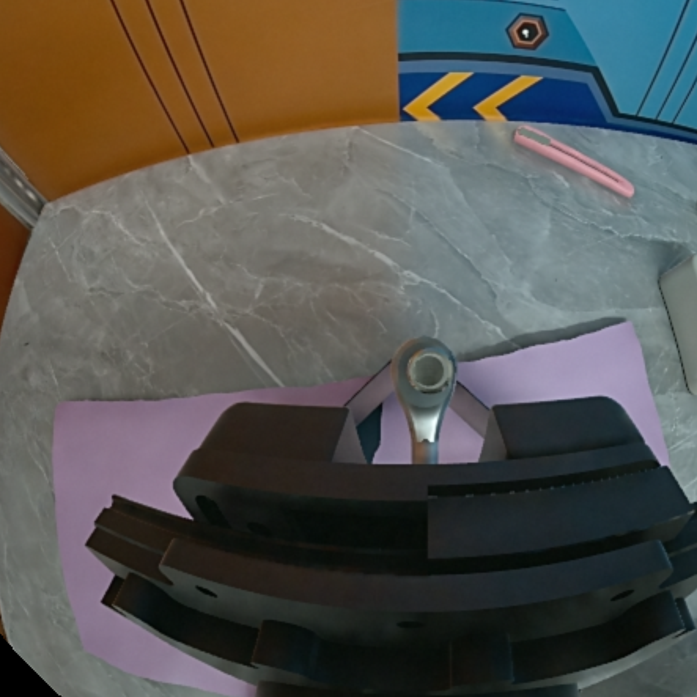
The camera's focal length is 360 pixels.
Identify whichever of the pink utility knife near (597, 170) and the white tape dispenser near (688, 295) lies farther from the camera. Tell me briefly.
The pink utility knife is the farther one.
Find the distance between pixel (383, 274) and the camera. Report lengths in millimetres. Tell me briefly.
Roughly 280 mm from the viewpoint.
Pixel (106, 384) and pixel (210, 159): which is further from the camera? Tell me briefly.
My answer is pixel (210, 159).
